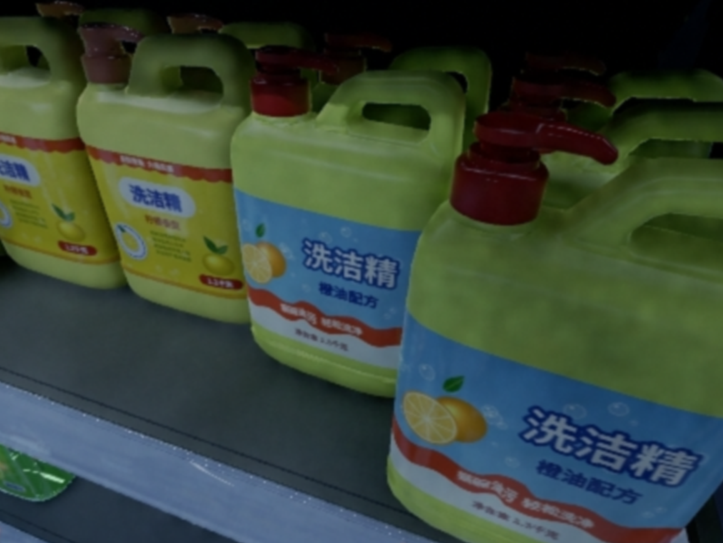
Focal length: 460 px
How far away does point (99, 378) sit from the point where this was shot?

Roughly 350 mm

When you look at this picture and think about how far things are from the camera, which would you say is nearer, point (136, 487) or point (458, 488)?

Point (458, 488)

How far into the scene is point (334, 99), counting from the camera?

Roughly 251 mm

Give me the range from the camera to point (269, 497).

Roughly 281 mm

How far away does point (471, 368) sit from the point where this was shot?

Roughly 180 mm

